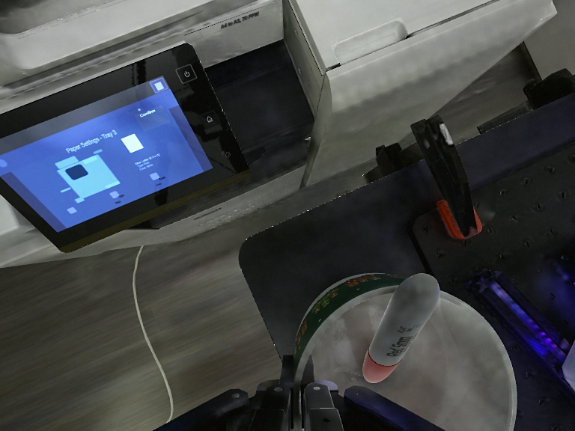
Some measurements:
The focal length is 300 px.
Input: whats closer to the camera the marker at 423,289 or pixel 329,216
Output: The marker at 423,289
Input: Estimate the real-world distance between pixel 394,35 and the marker at 423,289. Answer in cm.
Output: ~41.7 centimeters
Input: I'm wondering how far pixel 292,414 is from pixel 329,216. Answer in cm.
Output: ~16.2 centimeters
